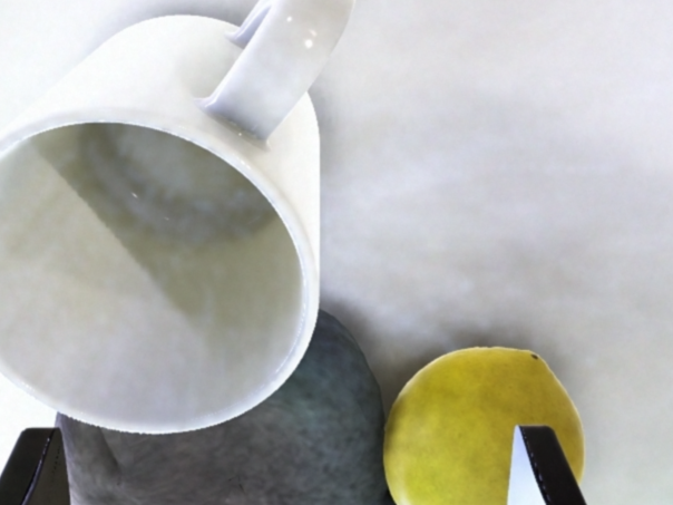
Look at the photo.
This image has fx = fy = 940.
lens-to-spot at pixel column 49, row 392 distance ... 25 centimetres
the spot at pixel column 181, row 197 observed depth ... 32 centimetres
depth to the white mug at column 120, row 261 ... 30 centimetres
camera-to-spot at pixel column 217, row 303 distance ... 29 centimetres
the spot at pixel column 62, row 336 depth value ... 26 centimetres
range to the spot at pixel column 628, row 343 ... 35 centimetres
